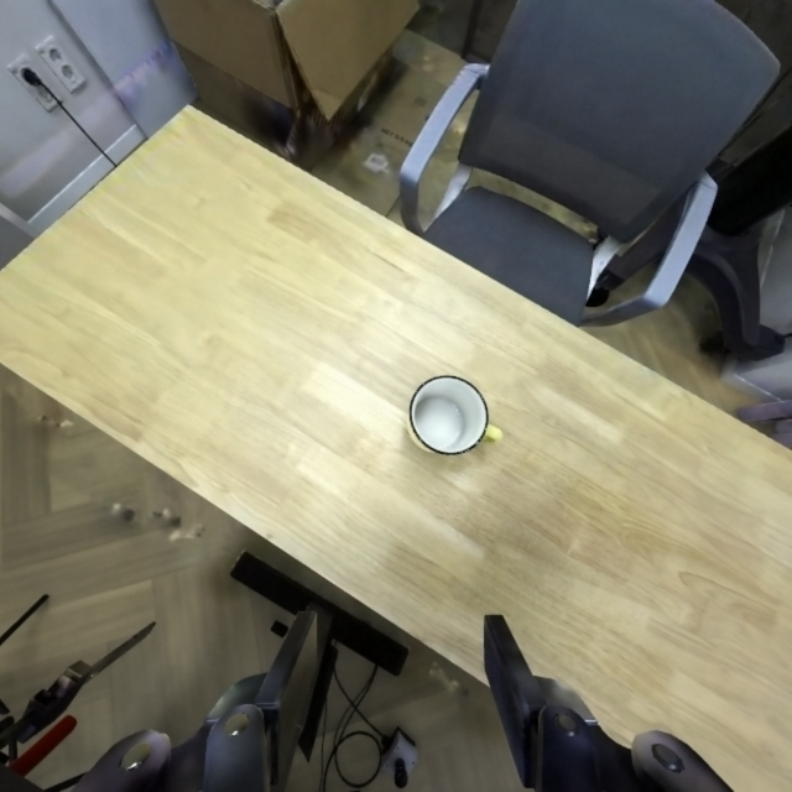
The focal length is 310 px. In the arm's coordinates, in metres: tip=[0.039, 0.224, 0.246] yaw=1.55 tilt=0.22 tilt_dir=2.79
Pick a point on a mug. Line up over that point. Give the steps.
Mug: pixel (457, 421)
Going straight down, the gripper lands at: (380, 514)
Error right in the picture ~ 0.108 m
Error up in the picture ~ 0.127 m
Picture right, in the arm's axes = (cos(yaw), sin(yaw)) = (cos(1.55), sin(1.55)) = (0.021, 1.000)
Picture up, in the arm's axes = (-sin(yaw), cos(yaw)) = (-1.000, 0.021)
Move = error right * picture right + error up * picture up = 0.108 * (0.021, 1.000) + 0.127 * (-1.000, 0.021) = (-0.125, 0.111) m
New position = tip + move = (0.039, 0.224) + (-0.125, 0.111) = (-0.086, 0.335) m
Distance to move = sqrt((-0.125)**2 + 0.111**2) = 0.167 m
Lined up already (within 0.02 m)? 0.167 >= 0.02, so no
